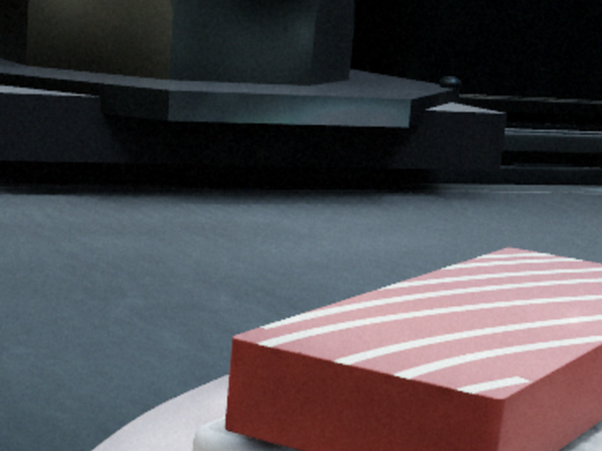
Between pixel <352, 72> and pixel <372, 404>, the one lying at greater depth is pixel <352, 72>.
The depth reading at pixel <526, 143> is 55.3 cm.
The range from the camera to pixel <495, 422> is 11.8 cm.
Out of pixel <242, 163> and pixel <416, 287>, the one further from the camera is pixel <242, 163>.
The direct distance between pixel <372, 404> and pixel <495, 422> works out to 1.1 cm.
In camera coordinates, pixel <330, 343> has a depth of 13.1 cm.
